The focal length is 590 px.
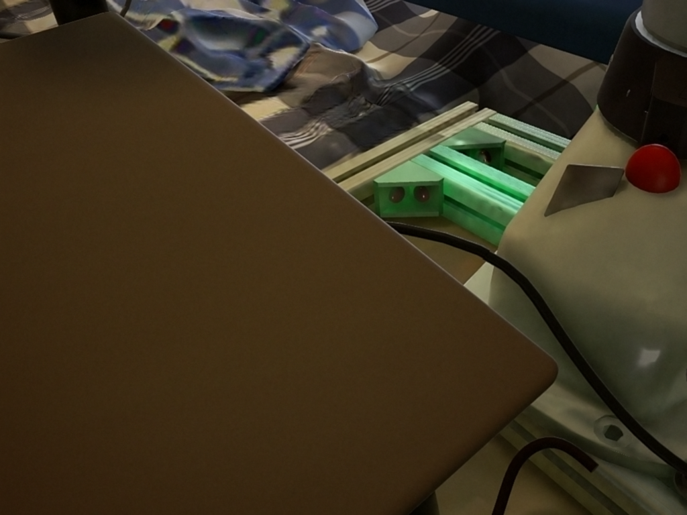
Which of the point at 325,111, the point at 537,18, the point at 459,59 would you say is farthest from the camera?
the point at 459,59

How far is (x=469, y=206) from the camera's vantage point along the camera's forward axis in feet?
1.45

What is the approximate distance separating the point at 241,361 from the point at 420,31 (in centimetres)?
101.5

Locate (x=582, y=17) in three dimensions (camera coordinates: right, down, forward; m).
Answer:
(0.236, -0.237, 0.578)

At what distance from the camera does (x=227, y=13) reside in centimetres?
101.1

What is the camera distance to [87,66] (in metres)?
0.26

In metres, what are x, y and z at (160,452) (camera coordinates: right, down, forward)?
(-0.038, 0.041, 0.122)

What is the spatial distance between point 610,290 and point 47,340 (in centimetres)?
21.6

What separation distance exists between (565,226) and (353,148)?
480mm

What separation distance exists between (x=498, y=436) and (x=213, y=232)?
21.8 cm

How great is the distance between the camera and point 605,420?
26.9 centimetres

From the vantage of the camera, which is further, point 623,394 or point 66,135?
point 623,394

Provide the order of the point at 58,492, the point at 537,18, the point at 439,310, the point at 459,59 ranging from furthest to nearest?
the point at 459,59
the point at 537,18
the point at 439,310
the point at 58,492

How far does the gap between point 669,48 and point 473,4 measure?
1.612ft

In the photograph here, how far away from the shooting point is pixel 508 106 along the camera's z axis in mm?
821

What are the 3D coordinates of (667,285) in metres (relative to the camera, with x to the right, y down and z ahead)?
(0.134, 0.012, 0.242)

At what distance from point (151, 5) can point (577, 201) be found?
1.05m

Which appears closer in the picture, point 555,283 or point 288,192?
point 288,192

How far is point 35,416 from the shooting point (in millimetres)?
129

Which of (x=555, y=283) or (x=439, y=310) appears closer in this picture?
(x=439, y=310)

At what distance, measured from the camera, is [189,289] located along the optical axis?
0.15 metres

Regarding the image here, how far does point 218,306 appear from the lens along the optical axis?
15.0cm

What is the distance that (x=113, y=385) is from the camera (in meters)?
0.13
